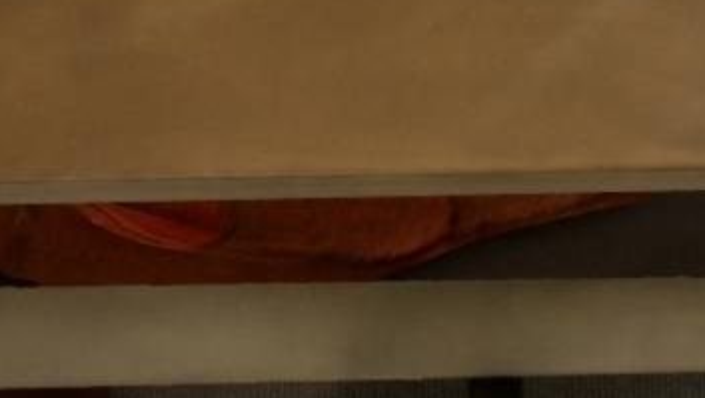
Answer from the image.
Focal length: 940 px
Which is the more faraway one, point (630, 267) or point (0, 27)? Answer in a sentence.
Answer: Point (630, 267) sits farther back.
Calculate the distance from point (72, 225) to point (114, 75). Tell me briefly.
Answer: Straight line: 21.0 centimetres.
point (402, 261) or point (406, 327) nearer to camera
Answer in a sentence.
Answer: Point (406, 327) sits closer.
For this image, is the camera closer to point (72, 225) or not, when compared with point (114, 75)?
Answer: nope
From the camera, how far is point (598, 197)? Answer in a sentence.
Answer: It's 34.1 centimetres away.
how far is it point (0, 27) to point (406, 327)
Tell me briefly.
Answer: ~8.3 centimetres
